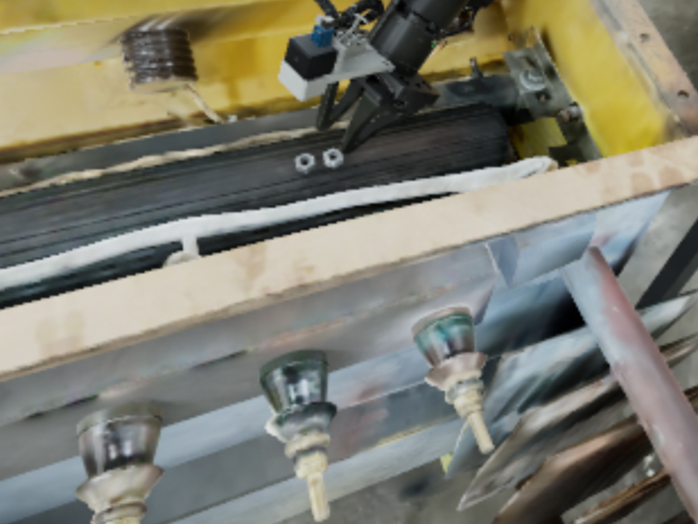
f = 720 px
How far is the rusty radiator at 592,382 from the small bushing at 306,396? Roughly 279 mm in a straight line.
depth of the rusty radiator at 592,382 That's 693 mm.
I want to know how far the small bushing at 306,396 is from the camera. Maybe 592 mm.
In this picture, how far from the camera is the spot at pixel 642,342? The spot at pixel 642,342 sits about 676 mm away.
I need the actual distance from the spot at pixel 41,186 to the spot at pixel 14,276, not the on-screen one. Estimated: 135 mm.
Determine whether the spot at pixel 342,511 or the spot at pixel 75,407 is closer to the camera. The spot at pixel 75,407 is in front.
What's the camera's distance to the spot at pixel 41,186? 789 mm, roughly.
